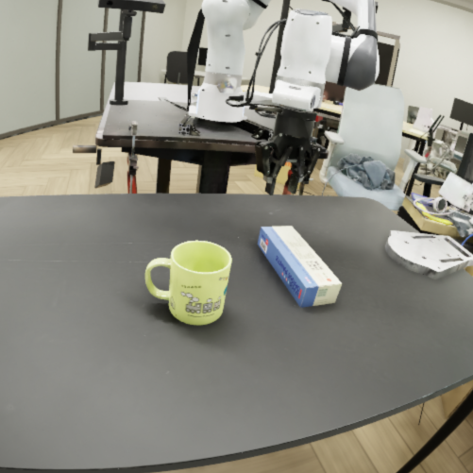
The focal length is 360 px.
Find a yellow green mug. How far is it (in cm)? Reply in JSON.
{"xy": [195, 294], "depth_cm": 48.1}
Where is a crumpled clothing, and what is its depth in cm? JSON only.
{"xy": [368, 168], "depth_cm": 201.1}
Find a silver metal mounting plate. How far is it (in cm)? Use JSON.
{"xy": [431, 249], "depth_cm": 77.4}
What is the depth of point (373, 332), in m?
0.53
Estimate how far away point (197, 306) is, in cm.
49.2
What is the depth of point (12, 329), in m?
0.45
